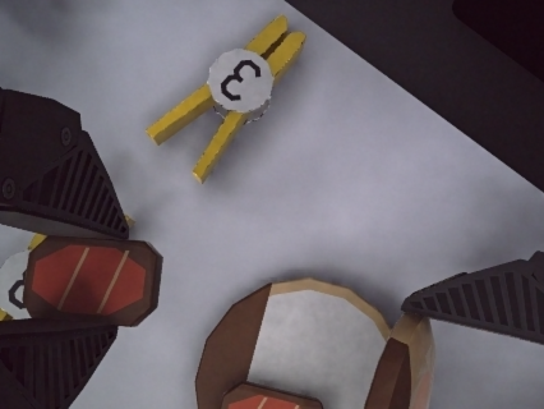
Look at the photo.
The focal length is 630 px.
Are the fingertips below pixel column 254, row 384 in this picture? no
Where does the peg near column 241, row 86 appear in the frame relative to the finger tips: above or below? above
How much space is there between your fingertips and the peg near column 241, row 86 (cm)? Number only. 10.0
